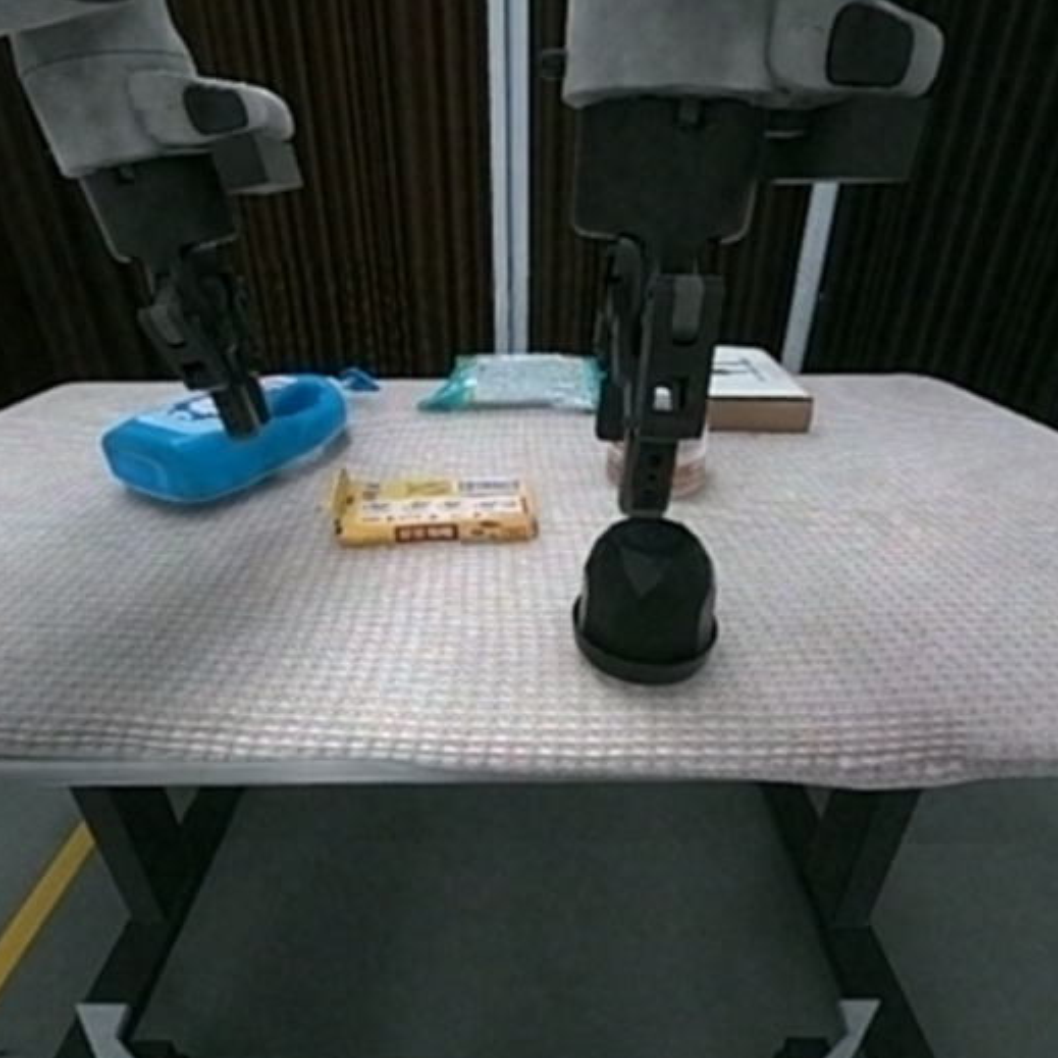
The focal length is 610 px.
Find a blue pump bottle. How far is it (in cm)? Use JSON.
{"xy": [180, 435], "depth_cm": 49.8}
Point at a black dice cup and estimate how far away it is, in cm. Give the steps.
Location: (655, 598)
Edges: (581, 583), (715, 596)
Apparent span = sqrt((715 - 581)^2 + (596 - 583)^2) = 135 px
Actual span: about 6.9 cm
Depth = focal length * actual span / apparent span = 610 * 6.9 / 135 = 31.2 cm
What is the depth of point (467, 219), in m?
0.943
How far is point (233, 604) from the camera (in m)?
0.393
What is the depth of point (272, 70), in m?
0.883
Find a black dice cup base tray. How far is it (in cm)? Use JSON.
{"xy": [594, 655], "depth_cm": 32.4}
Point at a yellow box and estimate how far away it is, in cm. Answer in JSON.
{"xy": [380, 502], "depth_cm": 47.5}
